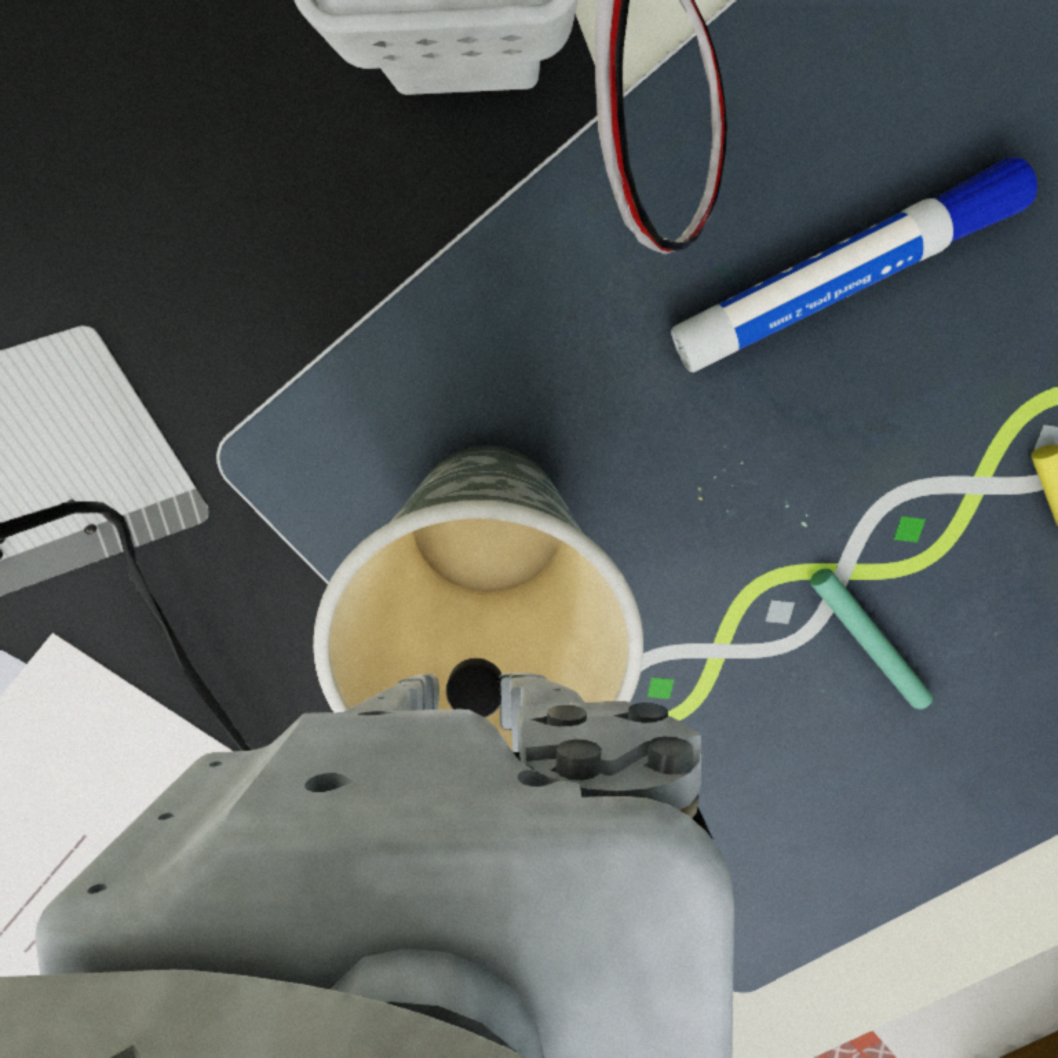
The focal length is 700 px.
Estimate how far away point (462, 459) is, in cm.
23.7
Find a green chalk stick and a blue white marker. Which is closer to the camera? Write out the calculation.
Green chalk stick: pixel (850, 606), depth ≈ 27.9 cm
Blue white marker: pixel (927, 227), depth ≈ 22.0 cm
Depths: 22.0 < 27.9
Closer: blue white marker
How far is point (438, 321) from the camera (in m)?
0.242
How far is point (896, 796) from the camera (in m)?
0.328
